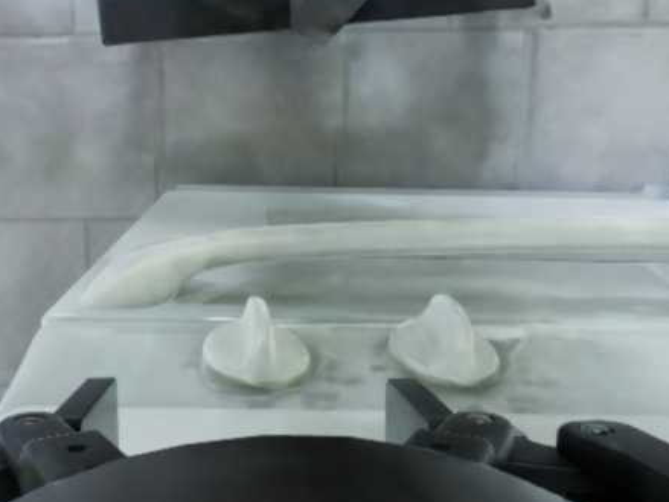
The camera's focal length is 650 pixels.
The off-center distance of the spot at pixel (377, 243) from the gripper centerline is 0.07 meters to the right.
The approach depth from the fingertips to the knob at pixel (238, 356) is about 0.12 meters.
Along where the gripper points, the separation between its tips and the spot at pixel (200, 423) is 0.09 meters.
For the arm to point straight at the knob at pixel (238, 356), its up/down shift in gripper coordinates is 0.01 meters down.
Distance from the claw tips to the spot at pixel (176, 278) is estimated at 0.21 meters.
